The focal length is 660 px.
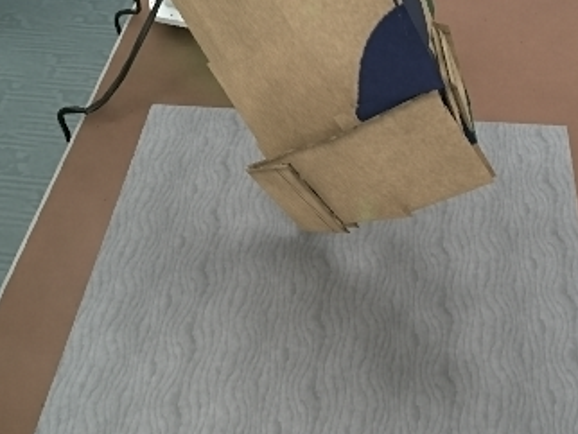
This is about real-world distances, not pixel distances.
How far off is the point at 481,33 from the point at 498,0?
3.26 inches

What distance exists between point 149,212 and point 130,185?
0.04 m

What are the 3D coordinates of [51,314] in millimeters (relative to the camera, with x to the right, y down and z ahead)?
(-246, 103, 709)

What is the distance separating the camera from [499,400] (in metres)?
0.50

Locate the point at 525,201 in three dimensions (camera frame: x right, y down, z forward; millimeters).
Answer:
(226, -15, 617)

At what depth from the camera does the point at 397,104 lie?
1.385ft

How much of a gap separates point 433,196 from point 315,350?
16.9 centimetres

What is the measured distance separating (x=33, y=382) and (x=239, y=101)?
35.1 cm

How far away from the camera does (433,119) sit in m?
0.41

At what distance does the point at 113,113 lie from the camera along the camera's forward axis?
891mm

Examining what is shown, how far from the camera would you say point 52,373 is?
666 mm

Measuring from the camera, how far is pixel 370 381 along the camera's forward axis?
51.8 cm

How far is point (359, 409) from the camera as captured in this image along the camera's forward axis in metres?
0.50

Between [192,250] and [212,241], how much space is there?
20 millimetres

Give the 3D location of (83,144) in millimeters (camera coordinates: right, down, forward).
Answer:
(-254, -89, 861)

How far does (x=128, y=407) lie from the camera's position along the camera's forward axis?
523mm

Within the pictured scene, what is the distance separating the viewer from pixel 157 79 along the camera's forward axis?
927mm

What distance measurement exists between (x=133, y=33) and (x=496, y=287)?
0.67 m
